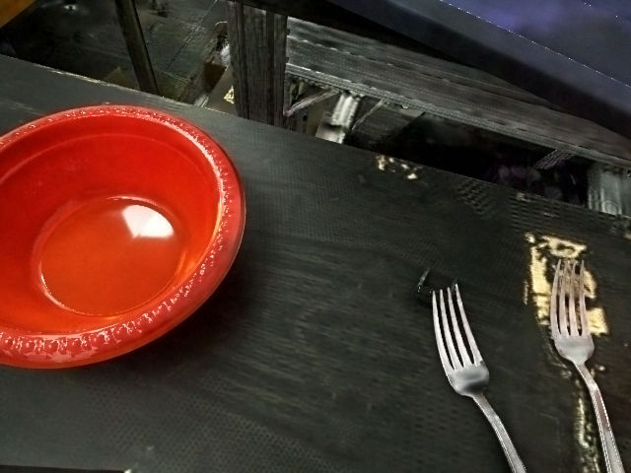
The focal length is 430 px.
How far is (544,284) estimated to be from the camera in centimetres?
30.8

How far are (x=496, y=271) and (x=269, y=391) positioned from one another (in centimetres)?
17.9

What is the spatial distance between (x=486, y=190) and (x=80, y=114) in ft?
0.991

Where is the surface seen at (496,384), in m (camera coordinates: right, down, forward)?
(0.112, 0.092, 0.267)

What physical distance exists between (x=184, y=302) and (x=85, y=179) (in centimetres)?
14.2

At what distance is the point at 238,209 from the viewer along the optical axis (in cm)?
25.5

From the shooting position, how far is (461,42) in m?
0.266

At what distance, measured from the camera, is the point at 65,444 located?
0.754ft

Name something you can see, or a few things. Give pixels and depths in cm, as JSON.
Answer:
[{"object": "fork", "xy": [471, 377], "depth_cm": 26.5}]

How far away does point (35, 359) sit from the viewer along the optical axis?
0.204m

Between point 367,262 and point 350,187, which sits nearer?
point 367,262

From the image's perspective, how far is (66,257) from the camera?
0.931 feet

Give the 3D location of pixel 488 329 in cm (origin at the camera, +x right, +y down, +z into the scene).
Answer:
(11.4, 6.2, 28.6)

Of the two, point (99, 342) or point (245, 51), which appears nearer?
point (99, 342)

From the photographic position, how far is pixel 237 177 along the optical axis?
0.268 meters

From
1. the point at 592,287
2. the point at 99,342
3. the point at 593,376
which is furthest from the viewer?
the point at 592,287

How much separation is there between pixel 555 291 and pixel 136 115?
0.301 metres

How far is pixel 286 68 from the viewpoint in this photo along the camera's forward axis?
369 mm
